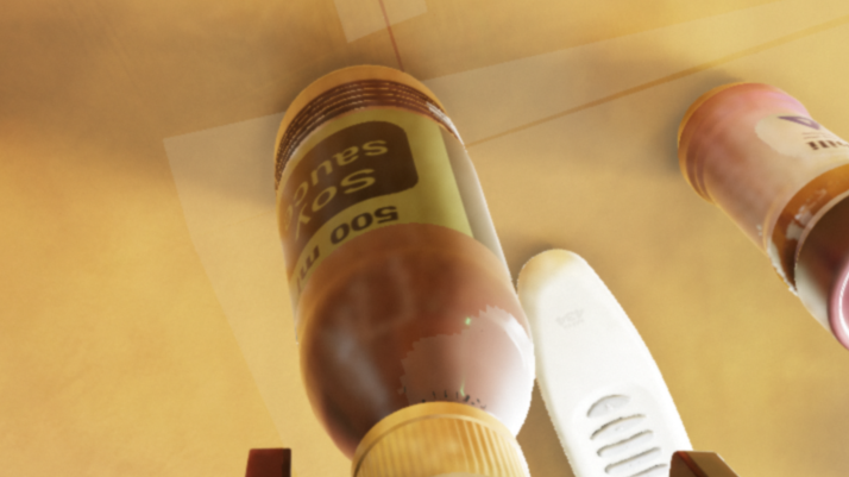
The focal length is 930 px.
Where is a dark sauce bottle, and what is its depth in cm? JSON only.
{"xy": [426, 315], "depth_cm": 19.3}
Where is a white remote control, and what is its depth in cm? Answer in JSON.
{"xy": [599, 356], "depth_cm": 36.7}
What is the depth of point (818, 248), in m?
0.257
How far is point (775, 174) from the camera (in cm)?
28.8
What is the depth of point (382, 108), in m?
0.287
